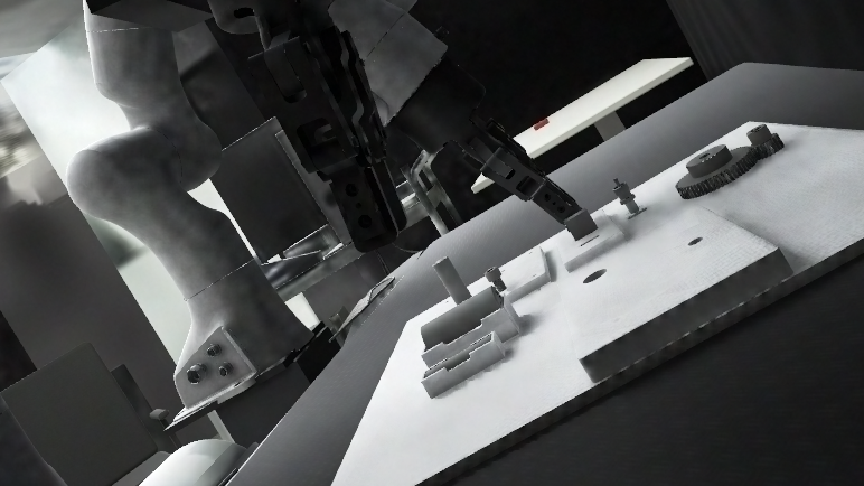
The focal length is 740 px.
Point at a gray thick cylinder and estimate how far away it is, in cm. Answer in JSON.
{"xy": [458, 320], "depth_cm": 50.5}
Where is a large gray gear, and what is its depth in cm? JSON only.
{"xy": [723, 164], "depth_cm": 55.4}
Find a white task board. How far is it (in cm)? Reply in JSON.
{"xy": [826, 178], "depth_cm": 43.0}
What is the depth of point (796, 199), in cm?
42.6
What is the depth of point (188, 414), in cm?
101.4
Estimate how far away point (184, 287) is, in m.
1.024
